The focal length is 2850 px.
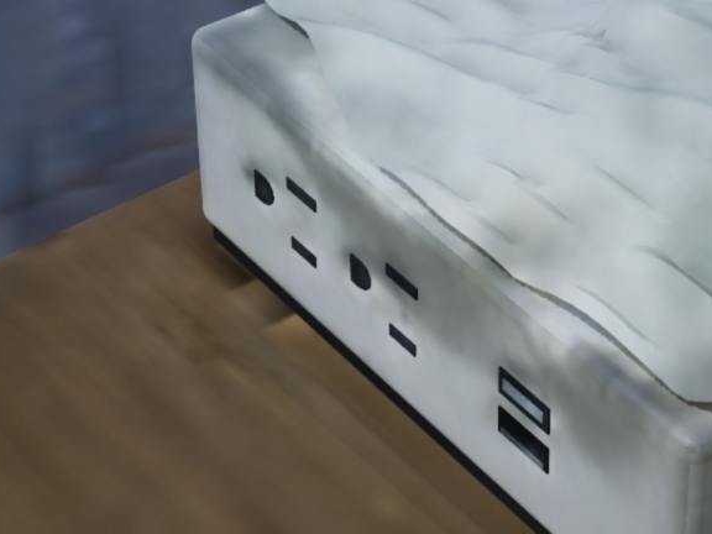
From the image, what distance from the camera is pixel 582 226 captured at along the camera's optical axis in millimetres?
444

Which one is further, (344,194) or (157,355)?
(157,355)

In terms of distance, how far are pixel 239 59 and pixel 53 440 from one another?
7.4 centimetres

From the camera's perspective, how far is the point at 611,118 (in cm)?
45.3

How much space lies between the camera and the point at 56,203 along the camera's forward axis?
0.59 meters

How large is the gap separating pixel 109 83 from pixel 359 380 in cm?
10.3

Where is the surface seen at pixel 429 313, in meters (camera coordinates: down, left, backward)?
(0.008, -0.012, -0.469)

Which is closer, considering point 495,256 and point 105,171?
point 495,256

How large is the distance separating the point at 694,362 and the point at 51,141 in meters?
0.20

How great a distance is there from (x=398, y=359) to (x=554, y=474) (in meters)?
0.04

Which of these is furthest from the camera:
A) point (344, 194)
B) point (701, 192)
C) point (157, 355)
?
point (157, 355)

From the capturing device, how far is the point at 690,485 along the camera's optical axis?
422 millimetres

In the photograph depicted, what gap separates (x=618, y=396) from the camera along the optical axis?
42.9cm

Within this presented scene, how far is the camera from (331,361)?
1.665 feet

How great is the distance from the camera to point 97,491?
485 millimetres

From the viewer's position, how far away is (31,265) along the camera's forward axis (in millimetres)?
533

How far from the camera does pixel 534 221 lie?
448 mm

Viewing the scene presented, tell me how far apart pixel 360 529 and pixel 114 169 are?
138mm

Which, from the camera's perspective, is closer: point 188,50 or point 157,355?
point 157,355

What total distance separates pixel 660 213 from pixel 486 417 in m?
0.05

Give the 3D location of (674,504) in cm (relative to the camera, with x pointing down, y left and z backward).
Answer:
(3.6, -4.8, -42.6)

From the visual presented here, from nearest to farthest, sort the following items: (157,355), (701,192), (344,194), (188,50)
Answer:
(701,192) < (344,194) < (157,355) < (188,50)

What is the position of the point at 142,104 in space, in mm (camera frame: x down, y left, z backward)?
(-33, 43, -577)
